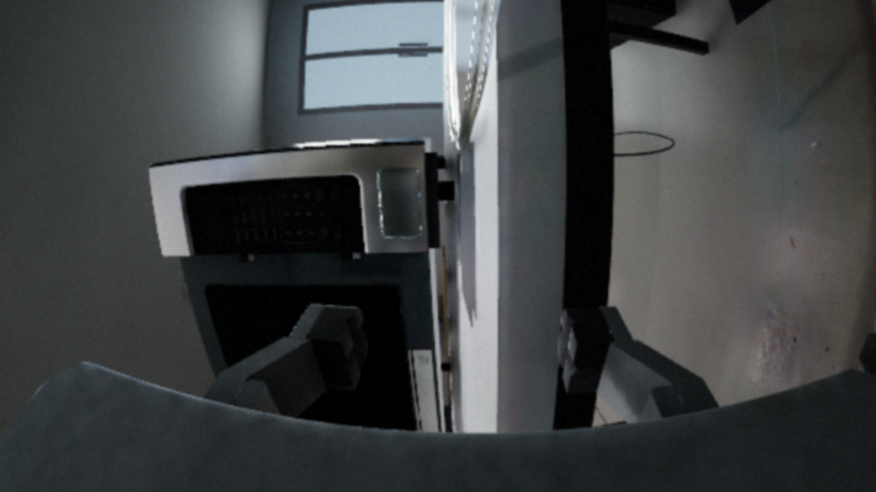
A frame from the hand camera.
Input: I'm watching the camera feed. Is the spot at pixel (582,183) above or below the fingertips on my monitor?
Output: above
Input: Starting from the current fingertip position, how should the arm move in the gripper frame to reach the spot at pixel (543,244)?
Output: right: 28 mm; up: 9 mm; forward: 35 mm
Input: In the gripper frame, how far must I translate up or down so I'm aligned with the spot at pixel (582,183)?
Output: up: 17 mm
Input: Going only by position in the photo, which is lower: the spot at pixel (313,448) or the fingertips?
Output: the spot at pixel (313,448)
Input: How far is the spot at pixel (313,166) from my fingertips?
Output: 268 mm
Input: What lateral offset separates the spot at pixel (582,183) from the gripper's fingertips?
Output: right: 53 mm
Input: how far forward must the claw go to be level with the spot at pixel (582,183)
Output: 82 mm
